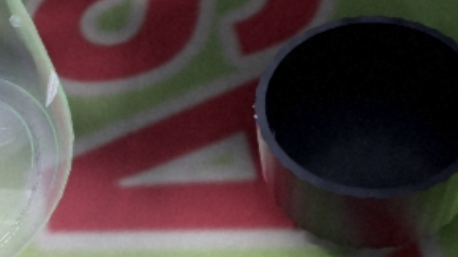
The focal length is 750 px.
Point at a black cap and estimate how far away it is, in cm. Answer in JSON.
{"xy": [419, 109], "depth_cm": 14.7}
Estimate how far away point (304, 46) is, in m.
0.138
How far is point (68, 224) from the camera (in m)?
0.142
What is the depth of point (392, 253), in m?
0.133
